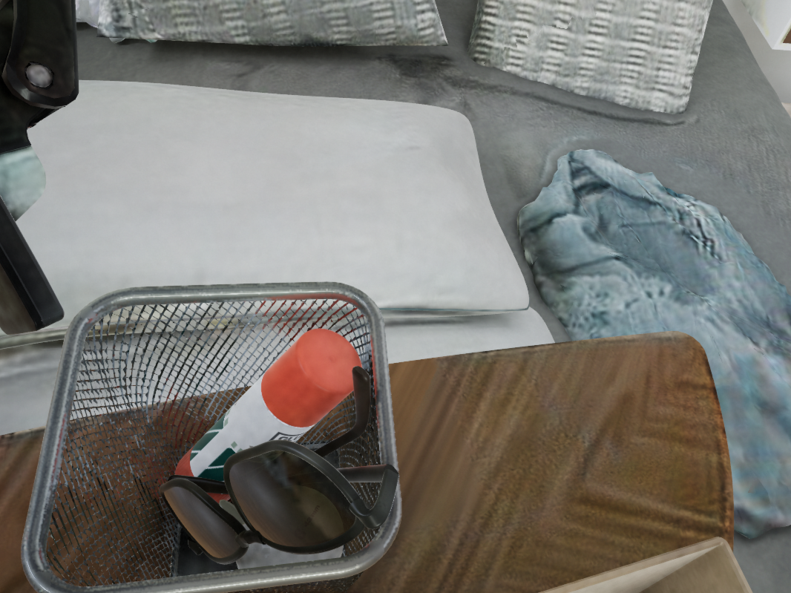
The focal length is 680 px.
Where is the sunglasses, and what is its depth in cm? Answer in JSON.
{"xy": [266, 499], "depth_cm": 20.4}
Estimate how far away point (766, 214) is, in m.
1.219
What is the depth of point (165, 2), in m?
1.027
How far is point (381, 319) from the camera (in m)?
0.236
